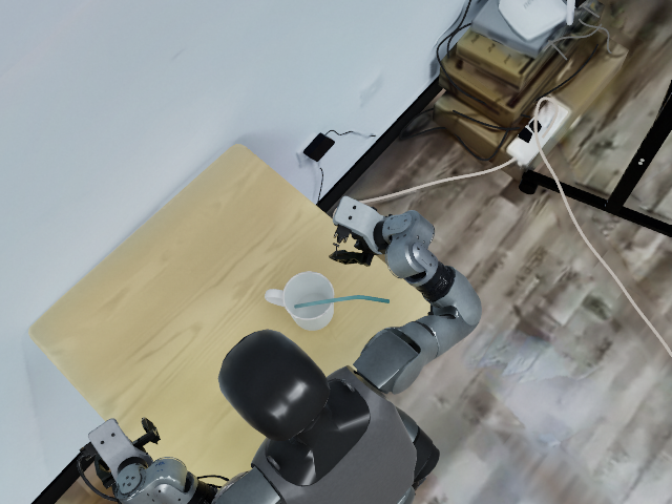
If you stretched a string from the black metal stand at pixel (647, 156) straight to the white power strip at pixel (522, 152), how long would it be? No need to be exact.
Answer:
~0.4 m
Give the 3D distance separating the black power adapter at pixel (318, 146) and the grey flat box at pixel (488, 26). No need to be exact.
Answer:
~0.6 m
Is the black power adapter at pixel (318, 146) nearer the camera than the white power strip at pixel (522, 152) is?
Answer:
Yes
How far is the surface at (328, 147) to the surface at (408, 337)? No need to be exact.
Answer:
~1.0 m
